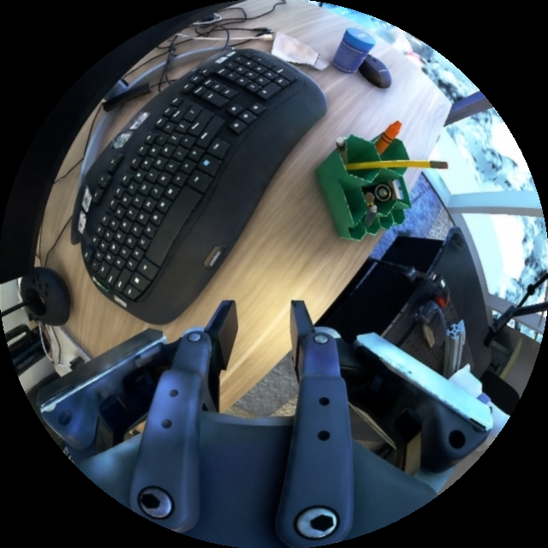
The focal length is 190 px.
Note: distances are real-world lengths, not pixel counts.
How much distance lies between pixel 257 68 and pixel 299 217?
0.246 metres

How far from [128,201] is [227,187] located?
0.459 ft

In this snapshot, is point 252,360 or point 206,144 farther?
point 252,360

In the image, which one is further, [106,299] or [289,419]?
[106,299]

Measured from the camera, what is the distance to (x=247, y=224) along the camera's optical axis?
256mm

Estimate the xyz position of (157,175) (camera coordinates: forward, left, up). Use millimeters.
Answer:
(188, 149, 126)

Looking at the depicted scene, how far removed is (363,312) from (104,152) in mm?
653

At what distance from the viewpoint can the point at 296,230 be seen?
262mm

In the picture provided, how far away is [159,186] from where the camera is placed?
0.633ft

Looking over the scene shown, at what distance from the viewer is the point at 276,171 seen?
23.4cm

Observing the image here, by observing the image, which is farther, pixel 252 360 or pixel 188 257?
pixel 252 360

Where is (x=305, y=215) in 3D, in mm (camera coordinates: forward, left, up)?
(258, -44, 83)

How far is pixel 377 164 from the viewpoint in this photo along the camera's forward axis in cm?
16.4

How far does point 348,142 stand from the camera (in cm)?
17.5

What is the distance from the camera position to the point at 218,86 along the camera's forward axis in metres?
0.162

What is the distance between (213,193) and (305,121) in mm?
170

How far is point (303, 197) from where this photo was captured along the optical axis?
0.252 meters
